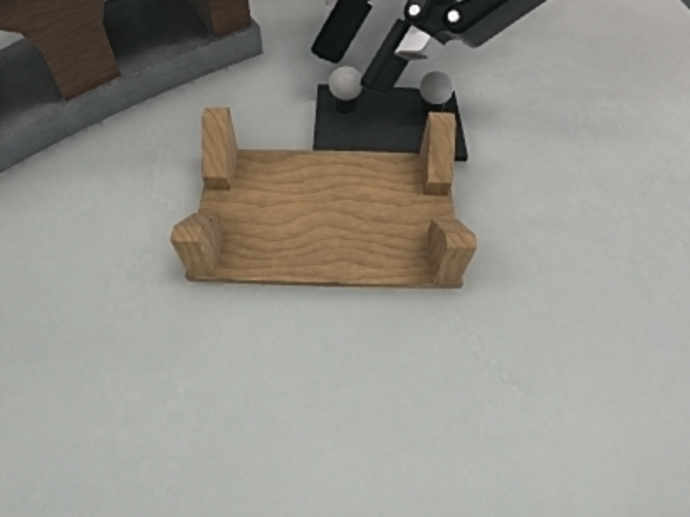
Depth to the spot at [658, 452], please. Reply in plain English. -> That's 16.6 cm.
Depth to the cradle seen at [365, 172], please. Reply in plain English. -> That's 22.6 cm.
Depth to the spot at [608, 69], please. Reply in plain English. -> That's 29.0 cm.
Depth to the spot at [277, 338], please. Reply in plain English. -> That's 19.1 cm.
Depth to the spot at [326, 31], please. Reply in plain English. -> That's 21.8 cm.
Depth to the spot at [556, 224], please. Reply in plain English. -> That's 22.2 cm.
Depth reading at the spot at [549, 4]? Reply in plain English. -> Close to 33.1 cm.
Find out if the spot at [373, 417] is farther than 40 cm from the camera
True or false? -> False
